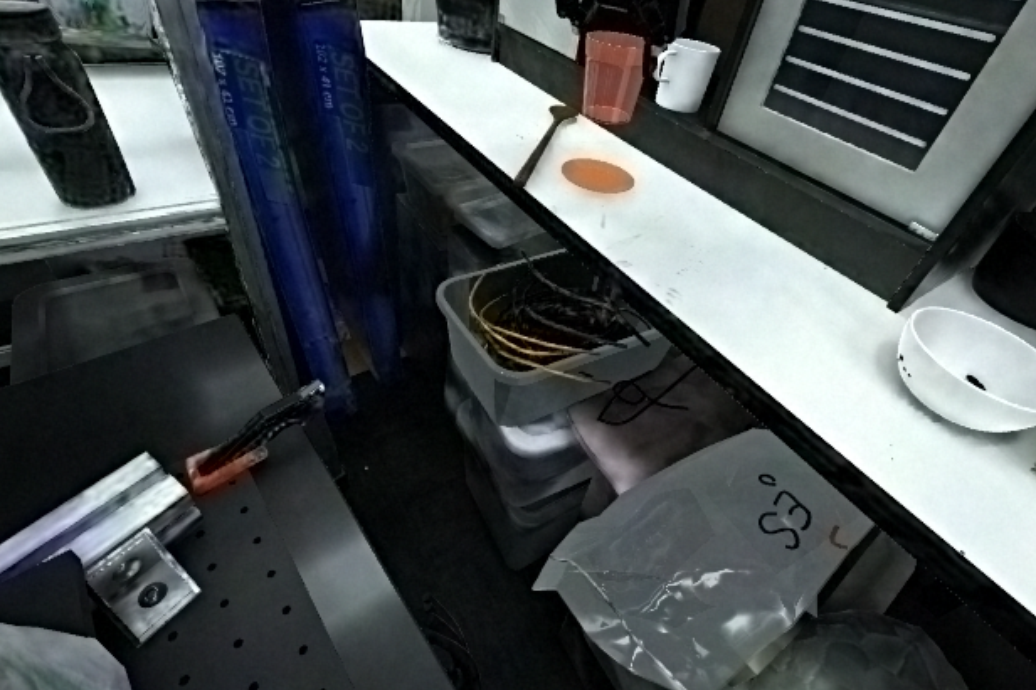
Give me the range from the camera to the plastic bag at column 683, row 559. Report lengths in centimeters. 36.7
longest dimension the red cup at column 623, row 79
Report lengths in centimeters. 10.8
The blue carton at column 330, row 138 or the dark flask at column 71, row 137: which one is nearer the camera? dark flask
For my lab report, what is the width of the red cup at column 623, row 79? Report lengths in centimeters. 6.2
